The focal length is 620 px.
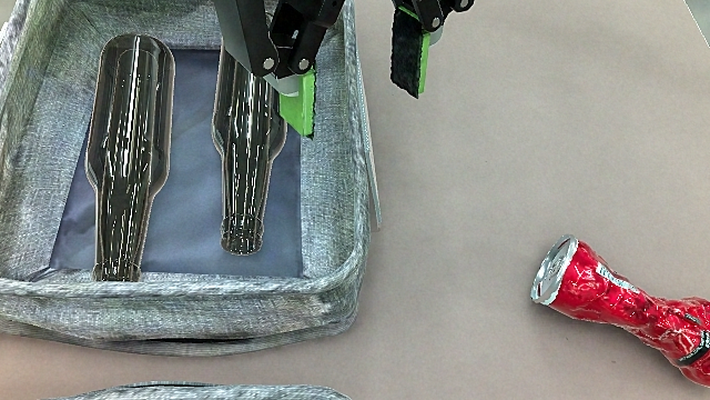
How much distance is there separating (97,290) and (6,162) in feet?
0.48

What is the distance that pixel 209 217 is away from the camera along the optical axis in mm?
424

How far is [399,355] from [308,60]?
202 millimetres

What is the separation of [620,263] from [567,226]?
4.6cm

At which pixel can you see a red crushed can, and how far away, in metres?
(586, 288), 0.381 metres

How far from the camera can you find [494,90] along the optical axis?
1.755ft

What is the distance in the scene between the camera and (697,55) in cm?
59.9

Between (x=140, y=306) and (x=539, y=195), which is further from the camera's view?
(x=539, y=195)

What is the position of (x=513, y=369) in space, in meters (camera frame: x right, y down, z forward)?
(0.101, 0.108, 0.395)

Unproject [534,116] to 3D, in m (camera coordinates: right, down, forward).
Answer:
(0.152, -0.071, 0.524)

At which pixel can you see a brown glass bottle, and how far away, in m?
(148,65), 0.428 m

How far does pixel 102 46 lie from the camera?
488mm

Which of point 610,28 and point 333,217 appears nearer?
point 333,217

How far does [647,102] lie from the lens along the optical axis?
1.809 ft

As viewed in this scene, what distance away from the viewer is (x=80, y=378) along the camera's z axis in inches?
14.08

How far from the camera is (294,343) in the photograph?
38.6cm

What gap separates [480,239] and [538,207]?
0.06 meters

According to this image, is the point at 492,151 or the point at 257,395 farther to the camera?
the point at 492,151

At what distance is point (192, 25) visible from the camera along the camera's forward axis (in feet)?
1.65
